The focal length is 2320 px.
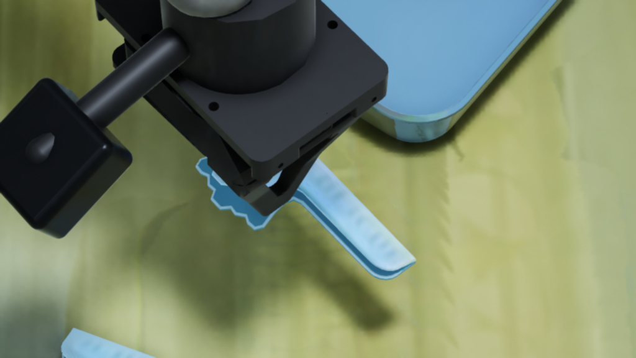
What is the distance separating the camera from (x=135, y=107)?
3.440 ft

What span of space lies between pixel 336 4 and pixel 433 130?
0.294 ft

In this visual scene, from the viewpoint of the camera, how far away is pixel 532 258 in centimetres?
100.3

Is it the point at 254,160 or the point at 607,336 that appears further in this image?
the point at 607,336

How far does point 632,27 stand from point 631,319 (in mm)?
154

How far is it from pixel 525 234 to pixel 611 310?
52 millimetres

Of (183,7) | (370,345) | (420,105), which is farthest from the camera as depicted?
(420,105)

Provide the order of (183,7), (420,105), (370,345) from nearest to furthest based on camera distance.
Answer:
(183,7), (370,345), (420,105)

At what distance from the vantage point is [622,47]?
1063 mm

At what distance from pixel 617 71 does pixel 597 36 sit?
21mm

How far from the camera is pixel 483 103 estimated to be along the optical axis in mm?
1047

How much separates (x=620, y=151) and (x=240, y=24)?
27.3 centimetres

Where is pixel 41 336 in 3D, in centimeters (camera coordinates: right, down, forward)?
(-11.7, 6.7, 98.6)

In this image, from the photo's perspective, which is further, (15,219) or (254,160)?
(15,219)

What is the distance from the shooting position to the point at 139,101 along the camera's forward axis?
3.446 ft

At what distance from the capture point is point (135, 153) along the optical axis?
40.75 inches

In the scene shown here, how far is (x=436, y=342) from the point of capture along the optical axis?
0.982m

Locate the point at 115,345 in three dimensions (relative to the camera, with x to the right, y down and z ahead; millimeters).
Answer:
(-85, 70, 978)

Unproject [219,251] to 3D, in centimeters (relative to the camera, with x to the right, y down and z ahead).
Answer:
(-4.3, 3.1, 100.7)

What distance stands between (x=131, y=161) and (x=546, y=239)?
0.242 m

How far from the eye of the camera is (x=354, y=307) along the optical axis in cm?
99.1

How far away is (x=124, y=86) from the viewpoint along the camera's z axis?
0.831m

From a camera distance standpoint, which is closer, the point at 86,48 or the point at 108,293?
the point at 108,293
